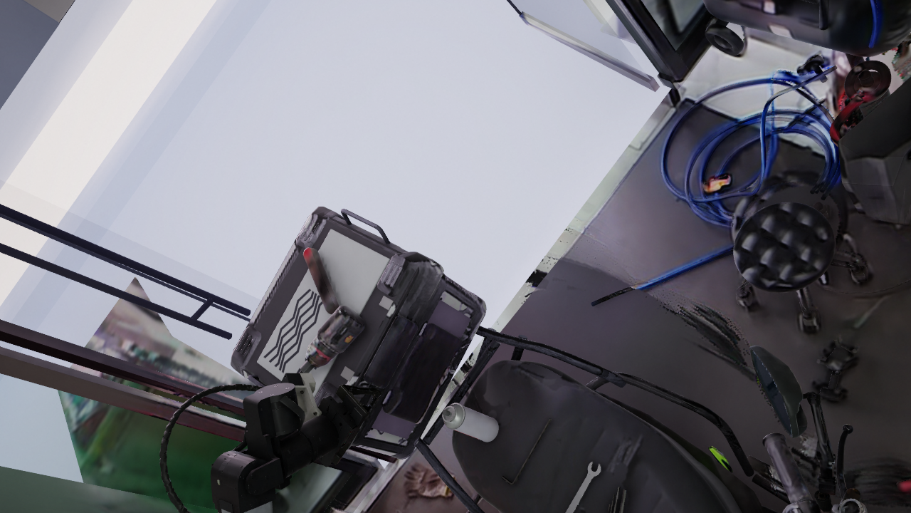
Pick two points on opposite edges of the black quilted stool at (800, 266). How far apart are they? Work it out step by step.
Physical size ≈ 28.0 cm
Endpoints: (800, 203), (800, 305)
Size in the image = 305 - 203 = 102 px
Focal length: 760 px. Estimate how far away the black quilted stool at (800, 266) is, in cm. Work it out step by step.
Depth = focal length * physical size / size in the image = 760 * 28.0 / 102 = 208.6 cm
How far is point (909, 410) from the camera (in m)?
1.893
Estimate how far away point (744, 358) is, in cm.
219.4
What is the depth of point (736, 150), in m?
2.477
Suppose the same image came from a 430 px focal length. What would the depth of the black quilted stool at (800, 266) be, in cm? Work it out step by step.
Depth = focal length * physical size / size in the image = 430 * 28.0 / 102 = 118.0 cm
